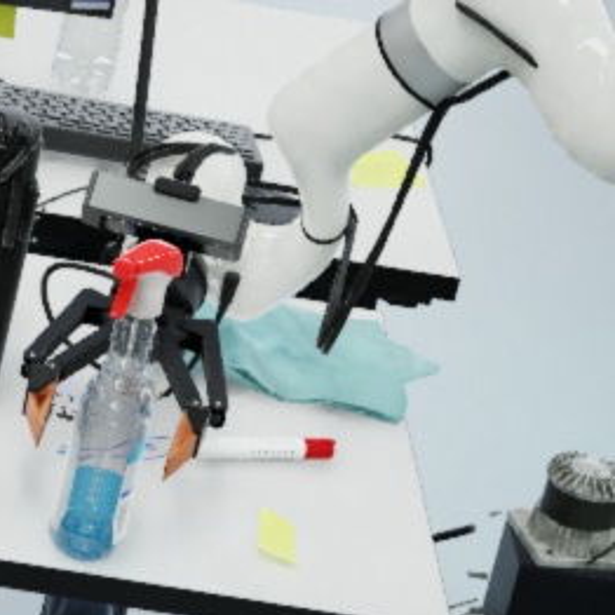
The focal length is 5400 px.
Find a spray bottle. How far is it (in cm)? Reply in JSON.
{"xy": [104, 465], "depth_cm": 441.4}
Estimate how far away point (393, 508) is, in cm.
465.9
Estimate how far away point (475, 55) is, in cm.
448.9
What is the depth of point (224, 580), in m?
4.481
